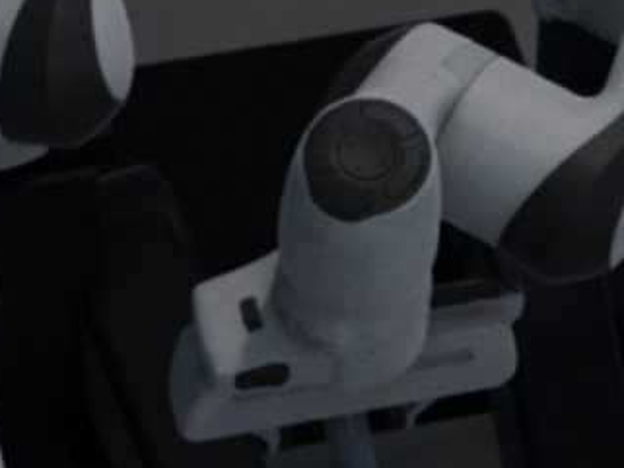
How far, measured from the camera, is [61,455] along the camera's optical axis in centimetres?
308.4

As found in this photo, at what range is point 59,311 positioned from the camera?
2.970 m

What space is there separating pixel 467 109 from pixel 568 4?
71.1 cm

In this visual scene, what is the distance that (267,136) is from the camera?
3242mm

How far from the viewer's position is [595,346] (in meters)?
2.906

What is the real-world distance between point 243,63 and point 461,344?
98.8 cm

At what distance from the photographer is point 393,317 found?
2257 mm

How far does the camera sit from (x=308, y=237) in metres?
2.197

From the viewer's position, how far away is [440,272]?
3.140 metres

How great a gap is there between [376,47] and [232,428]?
24.7 cm

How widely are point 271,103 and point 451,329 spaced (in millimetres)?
955

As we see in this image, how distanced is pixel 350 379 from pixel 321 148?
170mm

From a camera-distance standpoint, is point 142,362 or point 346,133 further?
point 142,362

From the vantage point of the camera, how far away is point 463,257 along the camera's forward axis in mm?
3079

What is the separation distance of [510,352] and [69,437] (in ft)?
2.425

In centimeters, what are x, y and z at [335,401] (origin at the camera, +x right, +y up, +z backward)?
(1.3, -9.7, -236.2)

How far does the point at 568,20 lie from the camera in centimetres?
294.3

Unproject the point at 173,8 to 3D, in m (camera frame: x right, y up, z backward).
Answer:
(-0.134, 0.220, -3.998)

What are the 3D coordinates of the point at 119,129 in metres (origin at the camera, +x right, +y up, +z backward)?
(-0.152, 0.083, -3.248)
